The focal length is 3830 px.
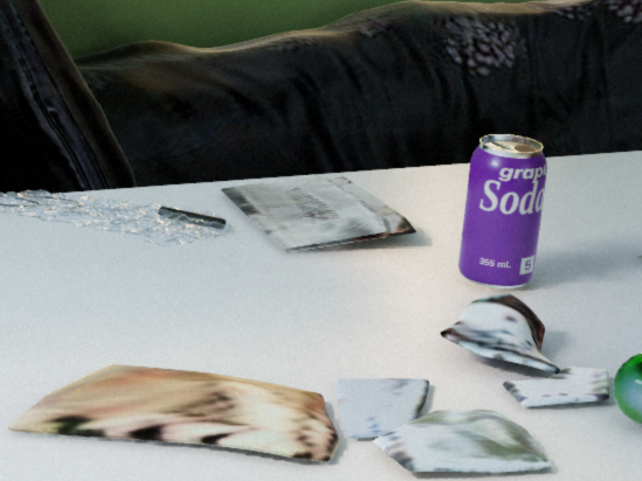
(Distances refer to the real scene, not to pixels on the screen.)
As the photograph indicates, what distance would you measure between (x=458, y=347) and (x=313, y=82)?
0.94 meters

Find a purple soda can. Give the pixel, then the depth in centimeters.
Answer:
(506, 263), 325.6 centimeters

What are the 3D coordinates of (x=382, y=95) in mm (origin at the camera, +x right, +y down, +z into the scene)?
(66, -154, 4049)

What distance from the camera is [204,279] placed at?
3.21 meters

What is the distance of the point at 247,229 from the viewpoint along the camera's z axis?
3359 mm

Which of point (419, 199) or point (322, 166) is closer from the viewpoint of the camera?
point (419, 199)

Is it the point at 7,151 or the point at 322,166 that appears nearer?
the point at 7,151

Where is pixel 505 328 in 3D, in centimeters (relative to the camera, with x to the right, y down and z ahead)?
(14.9, 7.1, 308.2)

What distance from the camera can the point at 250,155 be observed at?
3935 mm

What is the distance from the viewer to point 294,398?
9.533ft

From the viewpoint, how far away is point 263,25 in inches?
164.01

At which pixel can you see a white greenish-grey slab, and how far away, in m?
(488,440), 2.873 m

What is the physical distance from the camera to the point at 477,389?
3017mm

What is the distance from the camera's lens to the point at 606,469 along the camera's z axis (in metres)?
2.87

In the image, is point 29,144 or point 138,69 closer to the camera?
point 29,144

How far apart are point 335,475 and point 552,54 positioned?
4.667 ft

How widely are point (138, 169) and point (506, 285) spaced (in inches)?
27.67

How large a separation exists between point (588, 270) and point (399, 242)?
0.552 feet

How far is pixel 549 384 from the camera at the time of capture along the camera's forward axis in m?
3.02
